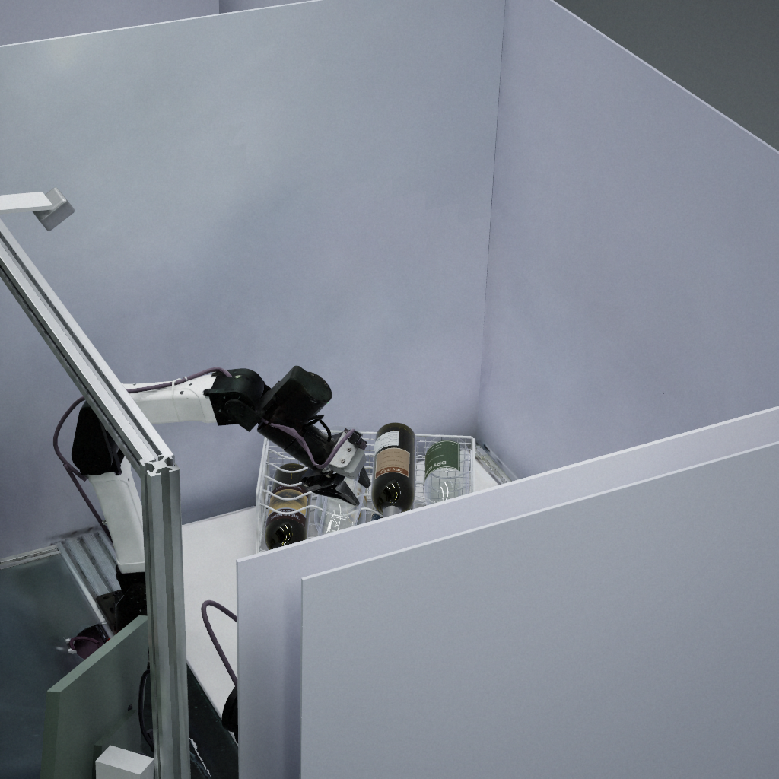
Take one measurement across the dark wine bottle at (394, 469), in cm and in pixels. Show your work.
Real size ≈ 7.3 cm
Edge pixels: (372, 469), (415, 470)
Size in the image = √((415 − 372)² + (470 − 469)²) = 43 px
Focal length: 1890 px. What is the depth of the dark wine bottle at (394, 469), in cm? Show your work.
Depth = focal length × real size ÷ size in the image = 1890 × 7.3 ÷ 43 = 320.9 cm
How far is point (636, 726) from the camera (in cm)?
218.8
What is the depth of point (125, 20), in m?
4.26
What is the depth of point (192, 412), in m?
2.82
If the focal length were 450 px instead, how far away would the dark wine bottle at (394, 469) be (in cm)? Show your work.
Depth = focal length × real size ÷ size in the image = 450 × 7.3 ÷ 43 = 76.4 cm
